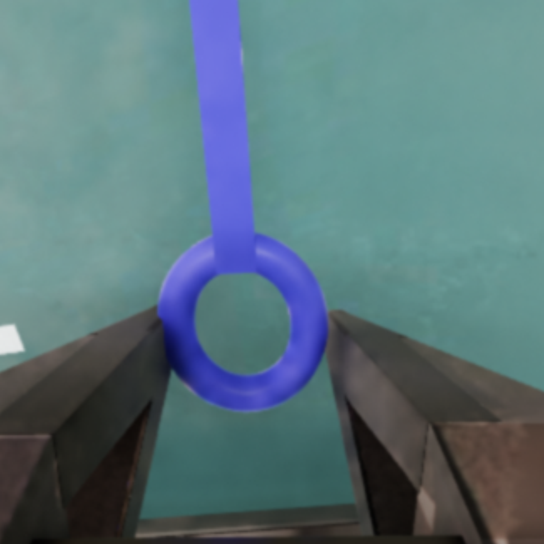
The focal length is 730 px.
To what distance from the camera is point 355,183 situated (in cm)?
20.1

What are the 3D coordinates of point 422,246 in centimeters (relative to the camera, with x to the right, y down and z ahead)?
(4.3, -0.7, 21.1)

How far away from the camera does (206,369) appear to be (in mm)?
159

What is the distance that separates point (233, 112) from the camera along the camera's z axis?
0.419ft

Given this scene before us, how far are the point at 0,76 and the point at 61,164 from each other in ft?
0.09

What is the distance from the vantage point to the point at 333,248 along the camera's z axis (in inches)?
8.34

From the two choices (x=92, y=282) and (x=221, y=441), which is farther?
(x=221, y=441)

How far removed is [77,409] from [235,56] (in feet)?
0.21

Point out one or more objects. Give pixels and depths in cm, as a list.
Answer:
- blue ring-ended strip [216, 9]: 11.8 cm

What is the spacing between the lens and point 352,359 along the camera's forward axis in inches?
5.69

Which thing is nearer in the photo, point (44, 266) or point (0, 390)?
point (0, 390)

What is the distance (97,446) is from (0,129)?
4.66 inches

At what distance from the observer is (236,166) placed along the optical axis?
0.13m

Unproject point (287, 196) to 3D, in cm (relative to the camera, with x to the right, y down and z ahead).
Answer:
(0.4, -2.1, 20.4)

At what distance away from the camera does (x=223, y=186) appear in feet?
0.44

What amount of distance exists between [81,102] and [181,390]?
98 mm

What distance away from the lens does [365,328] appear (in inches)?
6.04

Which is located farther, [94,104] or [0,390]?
[94,104]
